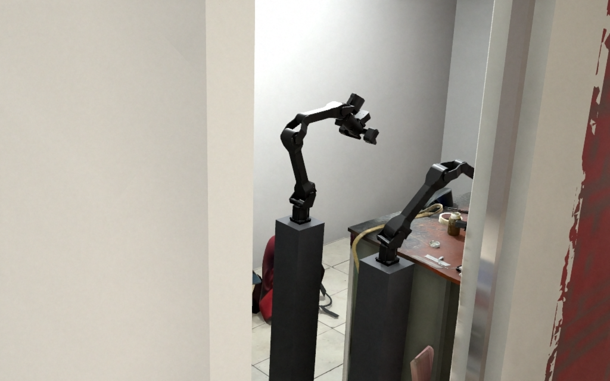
The z-distance from the camera to point (x=77, y=42) is 96.1 cm.
Point (x=215, y=61) and point (x=106, y=109) sit about 20.4 cm from each other.
Point (x=77, y=42) lies at a distance from point (x=12, y=350) of about 45.6 cm.
Looking through the camera, point (x=12, y=350) is about 101.4 cm away.
Seen from the camera, point (x=215, y=61) lies at a depth of 112.9 cm.
